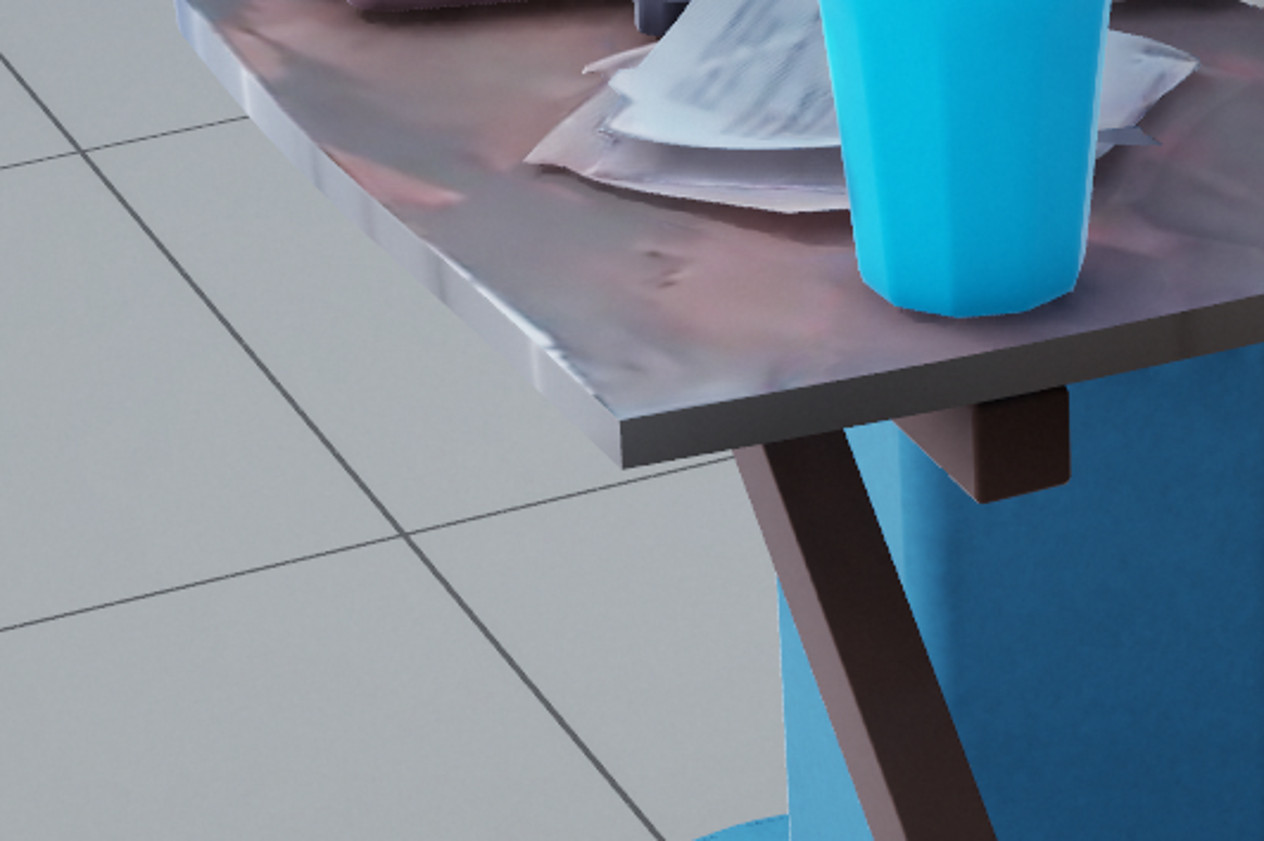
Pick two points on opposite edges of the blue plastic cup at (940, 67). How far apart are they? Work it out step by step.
Physical span ~ 6.1 cm
Endpoints: (829, 67), (1104, 67)
Span in pixels = 1104 - 829 = 275 px
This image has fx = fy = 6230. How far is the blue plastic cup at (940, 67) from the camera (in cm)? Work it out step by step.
Distance = focal length * physical span / span in pixels = 6230 * 6.1 / 275 = 138.2 cm
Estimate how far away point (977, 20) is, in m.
1.359
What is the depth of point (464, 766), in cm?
315.7
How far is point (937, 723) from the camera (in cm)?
149.4
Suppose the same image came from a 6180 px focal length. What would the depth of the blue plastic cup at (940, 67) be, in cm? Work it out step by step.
Distance = focal length * physical span / span in pixels = 6180 * 6.1 / 275 = 137.1 cm
